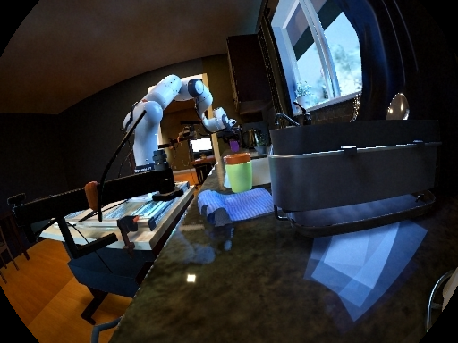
For the light green plastic cup seen at column 237, row 176, the width is 63mm.
Going straight from the cutlery box seen at column 337, row 135 to the grey cable seen at column 109, row 324 covers 344mm.
